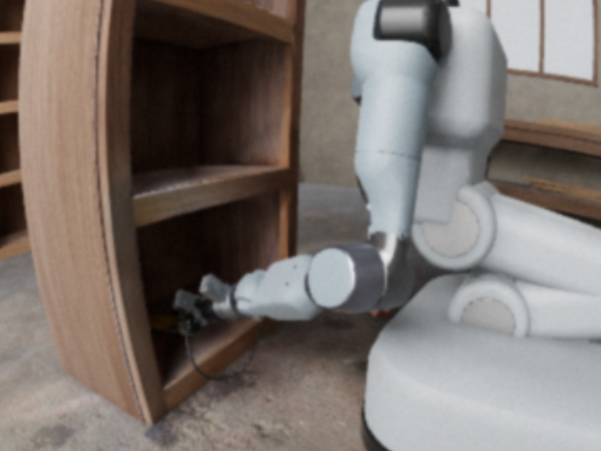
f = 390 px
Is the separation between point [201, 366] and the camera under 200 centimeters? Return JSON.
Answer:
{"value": true}
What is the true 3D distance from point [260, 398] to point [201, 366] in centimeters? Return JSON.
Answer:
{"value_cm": 16.0}
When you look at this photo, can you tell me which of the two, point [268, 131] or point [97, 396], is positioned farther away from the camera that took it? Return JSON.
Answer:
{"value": "point [268, 131]"}
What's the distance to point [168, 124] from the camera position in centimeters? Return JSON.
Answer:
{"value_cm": 117.9}
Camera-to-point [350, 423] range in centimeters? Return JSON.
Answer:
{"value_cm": 73.2}
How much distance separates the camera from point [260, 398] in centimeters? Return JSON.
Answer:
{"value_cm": 82.2}
